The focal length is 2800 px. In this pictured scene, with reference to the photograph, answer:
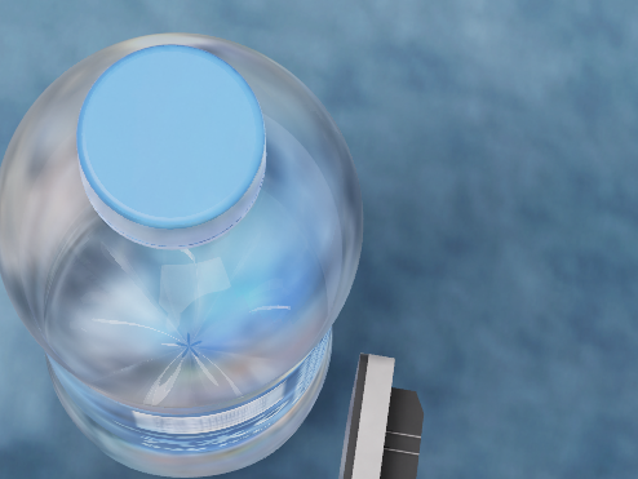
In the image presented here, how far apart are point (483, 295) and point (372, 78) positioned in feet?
0.197

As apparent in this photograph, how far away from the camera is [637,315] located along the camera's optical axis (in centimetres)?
68.0

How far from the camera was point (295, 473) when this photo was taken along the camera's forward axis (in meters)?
0.670

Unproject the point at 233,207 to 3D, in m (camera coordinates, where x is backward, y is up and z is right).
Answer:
(-0.433, 0.005, -0.013)

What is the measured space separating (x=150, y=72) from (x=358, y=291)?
25.1 centimetres

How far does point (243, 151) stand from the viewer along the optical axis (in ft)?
1.416

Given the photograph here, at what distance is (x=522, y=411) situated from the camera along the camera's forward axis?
67.5cm

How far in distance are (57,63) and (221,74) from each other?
10.14 inches

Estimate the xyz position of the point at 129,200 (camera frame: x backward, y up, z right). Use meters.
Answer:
(-0.430, 0.006, -0.029)

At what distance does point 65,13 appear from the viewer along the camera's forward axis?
0.688 metres

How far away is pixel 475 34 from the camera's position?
0.691 metres

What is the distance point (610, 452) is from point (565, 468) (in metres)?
0.011

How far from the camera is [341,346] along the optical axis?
676mm

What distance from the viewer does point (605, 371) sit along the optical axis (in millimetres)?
677

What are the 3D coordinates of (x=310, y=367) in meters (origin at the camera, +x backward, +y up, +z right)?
(-0.567, -0.026, -0.002)

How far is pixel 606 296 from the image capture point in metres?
0.680
